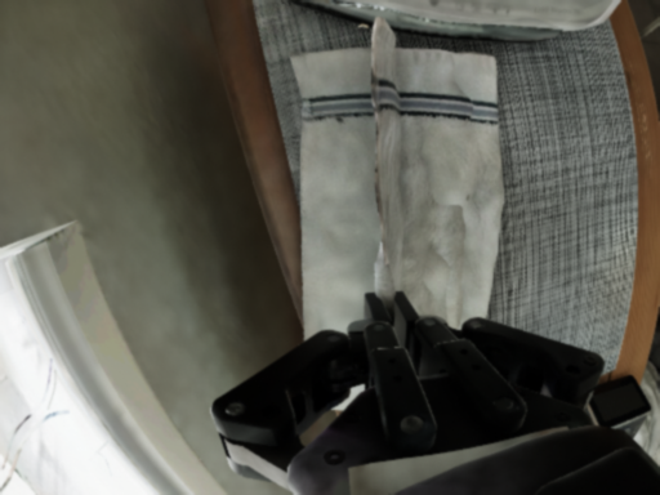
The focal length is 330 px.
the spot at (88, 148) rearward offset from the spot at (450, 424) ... 8.9 centimetres
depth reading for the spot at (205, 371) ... 24.2 centimetres
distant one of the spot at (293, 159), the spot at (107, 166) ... the spot at (293, 159)
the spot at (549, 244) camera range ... 24.2 centimetres
